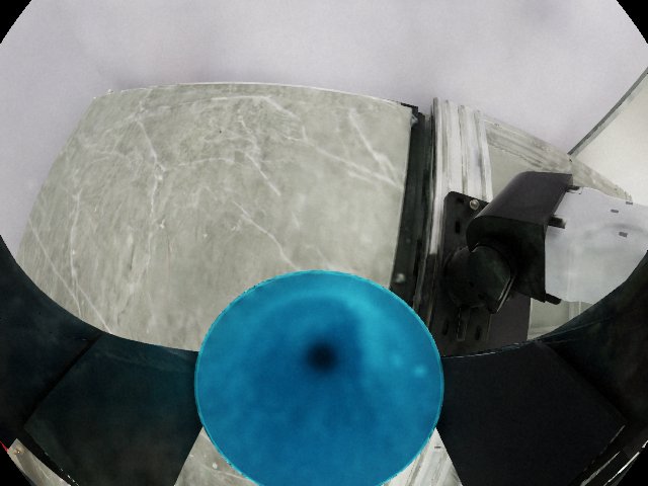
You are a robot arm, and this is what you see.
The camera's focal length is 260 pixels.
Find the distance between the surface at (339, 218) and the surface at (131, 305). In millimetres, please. 275
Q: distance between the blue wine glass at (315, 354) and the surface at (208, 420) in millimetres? 111
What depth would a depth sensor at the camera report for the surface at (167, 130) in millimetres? 334
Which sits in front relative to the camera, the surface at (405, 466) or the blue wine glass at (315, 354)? surface at (405, 466)
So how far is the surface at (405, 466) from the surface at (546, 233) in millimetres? 131
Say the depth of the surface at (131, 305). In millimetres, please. 253
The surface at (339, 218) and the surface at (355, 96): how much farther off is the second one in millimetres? 60
